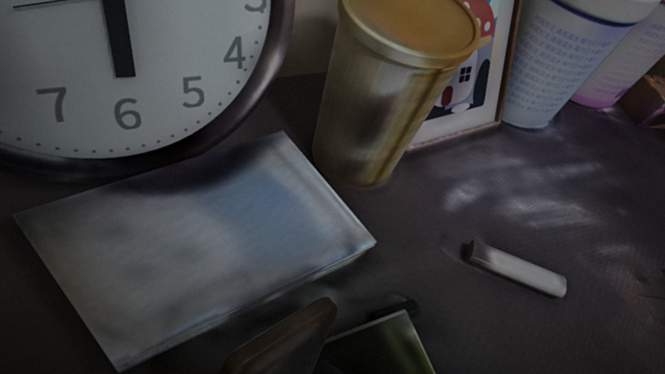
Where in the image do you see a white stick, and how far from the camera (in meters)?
(533, 275), 0.368 meters

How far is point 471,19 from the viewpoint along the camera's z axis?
0.308 meters

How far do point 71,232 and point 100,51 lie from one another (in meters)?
0.124

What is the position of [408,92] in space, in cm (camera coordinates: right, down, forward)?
(5.4, -6.6, 29.6)

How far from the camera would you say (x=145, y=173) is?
32.3 cm

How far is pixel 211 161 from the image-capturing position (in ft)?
1.130

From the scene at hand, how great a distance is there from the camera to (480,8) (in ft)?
1.305

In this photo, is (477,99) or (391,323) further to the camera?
(477,99)

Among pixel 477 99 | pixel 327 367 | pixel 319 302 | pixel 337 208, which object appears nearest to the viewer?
pixel 319 302

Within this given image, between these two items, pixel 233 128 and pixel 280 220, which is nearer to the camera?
pixel 280 220

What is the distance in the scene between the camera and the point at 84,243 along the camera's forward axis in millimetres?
282

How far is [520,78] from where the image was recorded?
46.6 centimetres

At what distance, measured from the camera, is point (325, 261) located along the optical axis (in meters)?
0.314

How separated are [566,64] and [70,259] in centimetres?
47.9

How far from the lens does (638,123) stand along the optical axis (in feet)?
1.863

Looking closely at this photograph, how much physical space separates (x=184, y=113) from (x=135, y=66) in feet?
0.168

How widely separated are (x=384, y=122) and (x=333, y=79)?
52 millimetres

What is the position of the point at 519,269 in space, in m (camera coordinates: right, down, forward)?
(0.163, 0.073, 0.368)
